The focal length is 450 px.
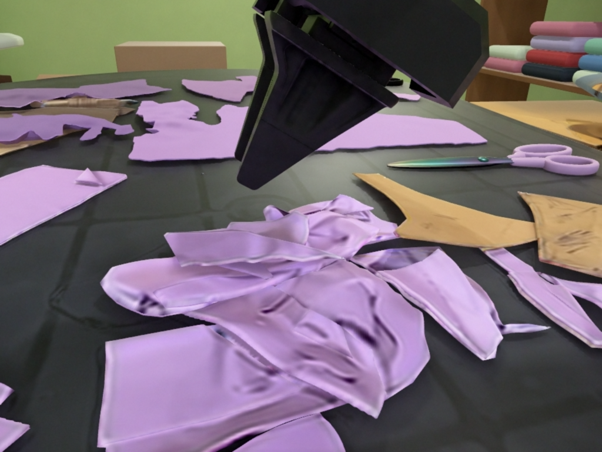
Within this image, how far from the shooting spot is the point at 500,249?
297mm

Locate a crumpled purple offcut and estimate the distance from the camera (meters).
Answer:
(354, 329), 0.205 meters

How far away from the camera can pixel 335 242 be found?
27.8 centimetres

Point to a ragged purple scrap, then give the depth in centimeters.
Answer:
(19,133), 45.5 centimeters

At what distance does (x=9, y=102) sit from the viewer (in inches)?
22.17

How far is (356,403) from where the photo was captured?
0.169 metres

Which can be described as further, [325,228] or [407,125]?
[407,125]

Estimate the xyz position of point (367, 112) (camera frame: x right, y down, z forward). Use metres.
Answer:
(0.027, -0.047, 0.186)

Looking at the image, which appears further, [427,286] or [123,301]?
[427,286]

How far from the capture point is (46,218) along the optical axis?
1.032 ft

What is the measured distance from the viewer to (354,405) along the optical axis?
0.169m

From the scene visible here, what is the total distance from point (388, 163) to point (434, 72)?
320 millimetres

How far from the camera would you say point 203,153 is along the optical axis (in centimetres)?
45.3

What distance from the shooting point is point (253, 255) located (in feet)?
0.810

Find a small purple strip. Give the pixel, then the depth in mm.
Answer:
[551,301], 241 mm

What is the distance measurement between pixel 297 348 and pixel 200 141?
33.8 centimetres

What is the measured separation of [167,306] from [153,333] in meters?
0.015

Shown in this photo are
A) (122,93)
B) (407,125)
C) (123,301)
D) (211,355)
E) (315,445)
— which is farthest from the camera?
(122,93)

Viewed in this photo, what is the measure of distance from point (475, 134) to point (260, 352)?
0.450 meters

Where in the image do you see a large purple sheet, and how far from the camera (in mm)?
(204, 138), 491 mm

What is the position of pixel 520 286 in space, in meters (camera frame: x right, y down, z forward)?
(0.125, 0.035, 0.254)
